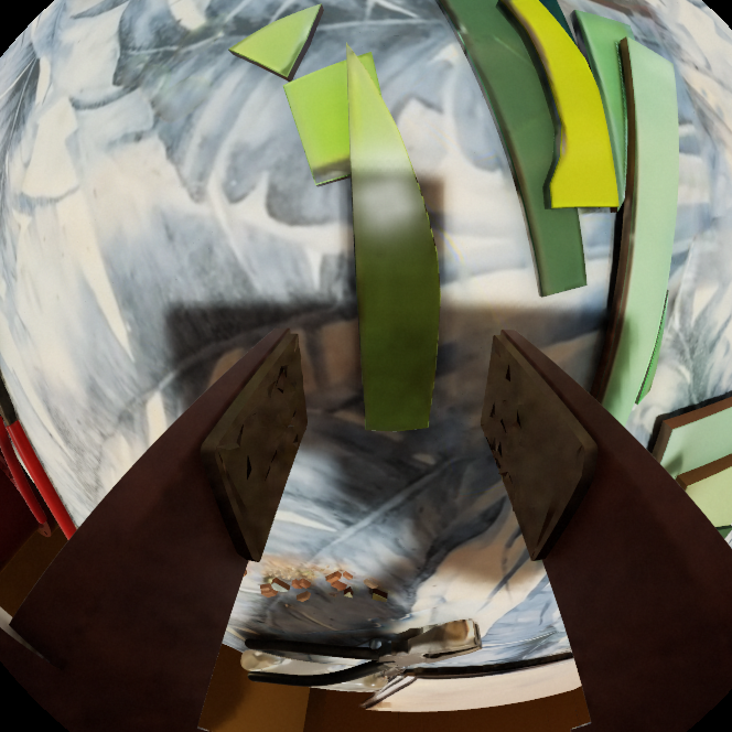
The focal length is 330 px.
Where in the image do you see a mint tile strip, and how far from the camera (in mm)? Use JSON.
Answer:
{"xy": [620, 347], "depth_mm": 86}

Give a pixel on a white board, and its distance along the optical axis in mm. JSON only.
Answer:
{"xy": [490, 684], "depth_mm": 202}

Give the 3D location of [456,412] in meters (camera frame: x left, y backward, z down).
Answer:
(-0.030, -0.107, 0.016)

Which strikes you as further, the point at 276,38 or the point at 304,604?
the point at 304,604

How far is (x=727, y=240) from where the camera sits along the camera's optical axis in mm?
71

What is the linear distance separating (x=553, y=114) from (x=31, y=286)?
0.22m

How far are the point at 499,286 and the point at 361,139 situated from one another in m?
0.06

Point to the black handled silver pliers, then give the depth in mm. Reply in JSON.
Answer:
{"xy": [444, 644], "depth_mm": 149}

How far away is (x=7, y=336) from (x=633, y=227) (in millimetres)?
293

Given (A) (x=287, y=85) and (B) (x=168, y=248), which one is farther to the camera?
(B) (x=168, y=248)

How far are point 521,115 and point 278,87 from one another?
7.1cm

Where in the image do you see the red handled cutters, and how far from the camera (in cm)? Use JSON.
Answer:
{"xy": [6, 404], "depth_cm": 12.3}

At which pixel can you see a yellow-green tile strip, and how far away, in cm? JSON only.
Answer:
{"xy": [572, 83], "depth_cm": 5.7}

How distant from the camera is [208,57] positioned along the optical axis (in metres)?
0.07

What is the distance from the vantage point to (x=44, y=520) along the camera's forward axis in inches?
6.74

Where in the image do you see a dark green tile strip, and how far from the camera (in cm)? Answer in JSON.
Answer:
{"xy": [482, 34], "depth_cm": 5.8}

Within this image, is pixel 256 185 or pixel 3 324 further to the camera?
pixel 3 324

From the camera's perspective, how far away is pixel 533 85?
6.3 centimetres

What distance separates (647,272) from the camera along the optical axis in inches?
2.97

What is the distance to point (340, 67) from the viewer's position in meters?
0.07

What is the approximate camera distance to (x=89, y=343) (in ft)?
0.35

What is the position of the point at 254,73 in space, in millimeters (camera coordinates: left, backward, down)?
(35, -70, -89)

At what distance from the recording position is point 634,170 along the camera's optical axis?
0.06 metres
